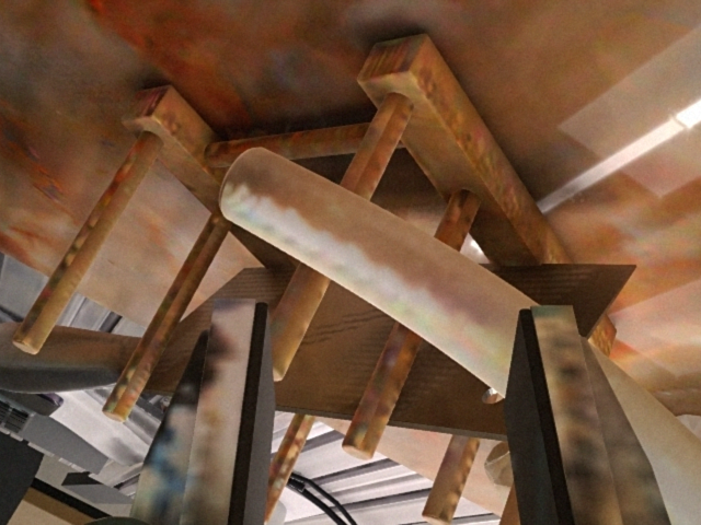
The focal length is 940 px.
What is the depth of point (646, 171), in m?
0.28
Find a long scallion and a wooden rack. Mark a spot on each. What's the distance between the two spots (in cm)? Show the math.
Long scallion: at (338, 236), depth ≈ 18.1 cm
Wooden rack: at (399, 86), depth ≈ 26.2 cm
Offset across the image ≈ 4.7 cm
Depth offset = 26.2 - 18.1 = 8.1 cm
Straight-line distance = √(offset across the image² + depth offset²) = √(4.7² + 8.1²) = 9.4 cm
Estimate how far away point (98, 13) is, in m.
0.32
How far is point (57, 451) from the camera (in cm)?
105.4
